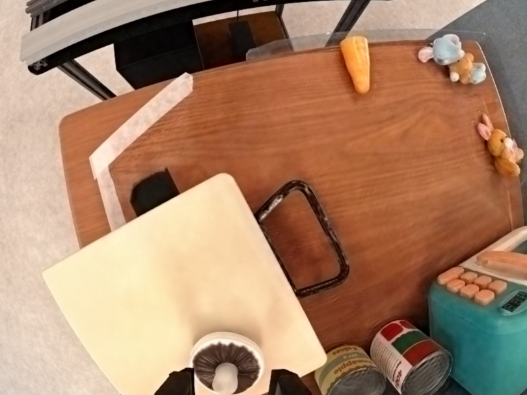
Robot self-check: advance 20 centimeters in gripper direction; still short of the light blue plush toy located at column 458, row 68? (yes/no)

No.

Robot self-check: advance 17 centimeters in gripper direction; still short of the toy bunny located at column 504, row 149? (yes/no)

No.

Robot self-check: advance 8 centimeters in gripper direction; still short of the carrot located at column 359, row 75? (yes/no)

Yes.

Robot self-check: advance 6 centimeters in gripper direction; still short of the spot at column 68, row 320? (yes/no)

No.

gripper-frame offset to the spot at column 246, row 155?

Right: 1.2 centimeters; up: 14.1 centimeters; forward: 13.6 centimeters.

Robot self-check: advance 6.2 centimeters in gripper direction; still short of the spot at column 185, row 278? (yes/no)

No.

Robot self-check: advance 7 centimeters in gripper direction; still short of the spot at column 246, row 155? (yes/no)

Yes.

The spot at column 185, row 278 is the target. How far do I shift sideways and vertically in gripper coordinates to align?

Left: 2.9 centimeters; up: 5.2 centimeters.

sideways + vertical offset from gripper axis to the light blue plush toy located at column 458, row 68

Right: 28.0 centimeters; up: 25.8 centimeters.

